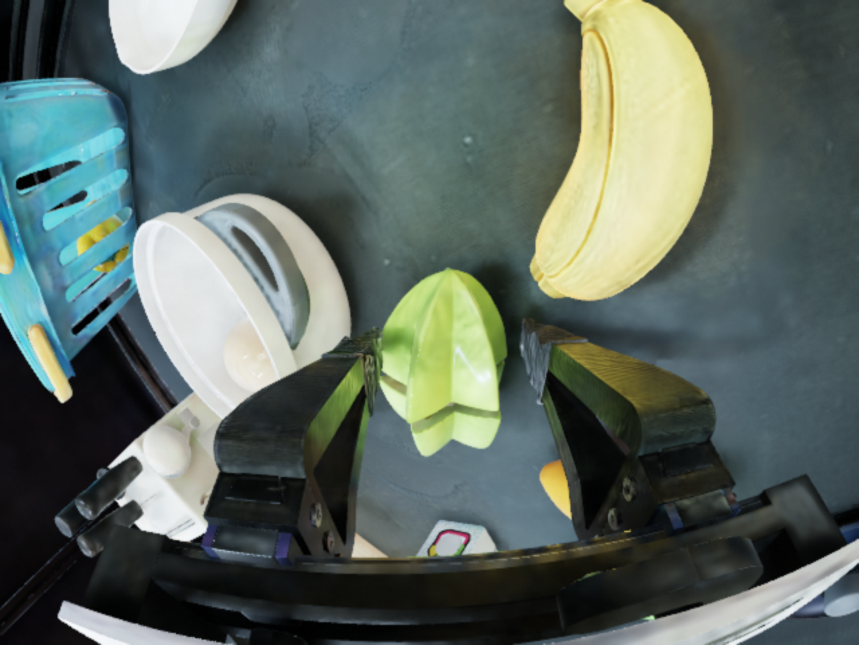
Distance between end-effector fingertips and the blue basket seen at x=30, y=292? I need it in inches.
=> 10.2 in
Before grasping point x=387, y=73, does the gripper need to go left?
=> yes
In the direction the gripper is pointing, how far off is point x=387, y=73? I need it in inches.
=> 1.2 in
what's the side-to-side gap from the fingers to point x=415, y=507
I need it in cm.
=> left by 1.7 cm
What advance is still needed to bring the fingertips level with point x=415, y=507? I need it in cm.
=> 2.8 cm
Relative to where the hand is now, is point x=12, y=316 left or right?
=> left
